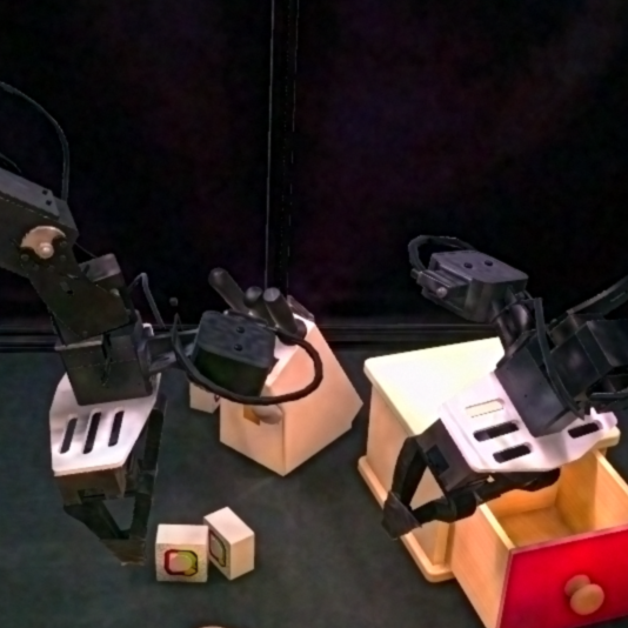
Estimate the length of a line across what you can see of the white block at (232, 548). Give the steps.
Actual span ≈ 5.2 cm
Edges: (225, 508), (237, 577)
Span in pixels = √((237 − 225)² + (577 − 508)²) = 70 px
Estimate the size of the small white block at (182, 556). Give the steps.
Actual span ≈ 4.2 cm
Edges: (182, 524), (182, 580)
Span in pixels = 580 − 524 = 56 px
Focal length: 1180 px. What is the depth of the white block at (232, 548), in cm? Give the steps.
Distance from the camera = focal length × actual span ÷ span in pixels = 1180 × 5.2 ÷ 70 = 87.7 cm
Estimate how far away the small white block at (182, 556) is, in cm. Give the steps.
Distance from the camera = focal length × actual span ÷ span in pixels = 1180 × 4.2 ÷ 56 = 88.5 cm
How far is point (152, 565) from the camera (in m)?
0.888
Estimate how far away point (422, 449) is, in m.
0.672
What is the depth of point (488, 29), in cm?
100.7
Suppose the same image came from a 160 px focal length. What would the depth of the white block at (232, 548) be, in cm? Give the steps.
Distance from the camera = focal length × actual span ÷ span in pixels = 160 × 5.2 ÷ 70 = 11.9 cm
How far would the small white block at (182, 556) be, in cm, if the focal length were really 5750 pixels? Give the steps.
Distance from the camera = focal length × actual span ÷ span in pixels = 5750 × 4.2 ÷ 56 = 431.2 cm
